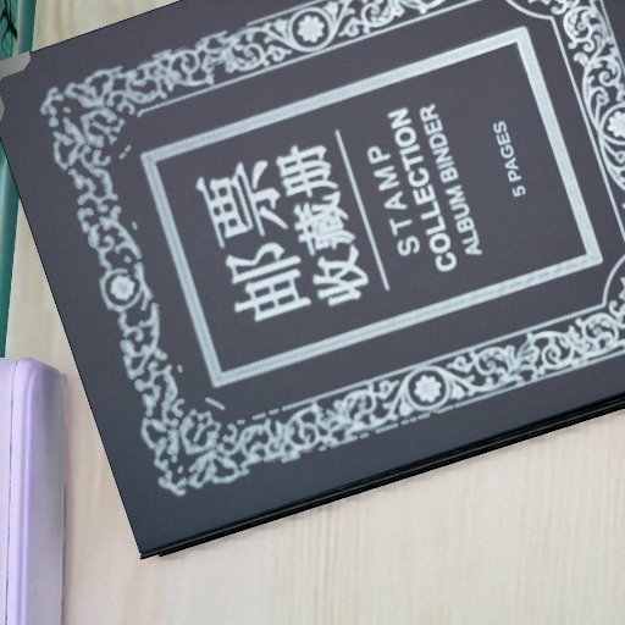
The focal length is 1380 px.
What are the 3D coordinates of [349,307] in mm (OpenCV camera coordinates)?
(18, -3, 672)

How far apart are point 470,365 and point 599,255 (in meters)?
0.082

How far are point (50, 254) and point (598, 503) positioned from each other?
0.304m

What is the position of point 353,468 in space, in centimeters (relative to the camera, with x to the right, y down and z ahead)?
(2.0, 7.6, 67.2)

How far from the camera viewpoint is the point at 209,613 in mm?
717

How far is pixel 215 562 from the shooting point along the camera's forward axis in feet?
2.364

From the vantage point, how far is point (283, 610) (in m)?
0.714

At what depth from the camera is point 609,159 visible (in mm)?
667

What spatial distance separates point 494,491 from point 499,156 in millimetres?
173

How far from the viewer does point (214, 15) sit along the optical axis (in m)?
0.673

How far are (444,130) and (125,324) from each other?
182mm

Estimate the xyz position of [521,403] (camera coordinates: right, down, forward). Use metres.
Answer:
(0.101, 0.044, 0.669)

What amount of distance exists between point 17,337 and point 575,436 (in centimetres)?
30.0

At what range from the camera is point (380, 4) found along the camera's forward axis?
0.670m

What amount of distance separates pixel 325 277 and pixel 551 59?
151mm

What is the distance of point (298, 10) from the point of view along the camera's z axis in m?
0.671

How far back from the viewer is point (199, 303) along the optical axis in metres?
0.674

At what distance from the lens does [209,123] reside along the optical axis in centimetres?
67.4
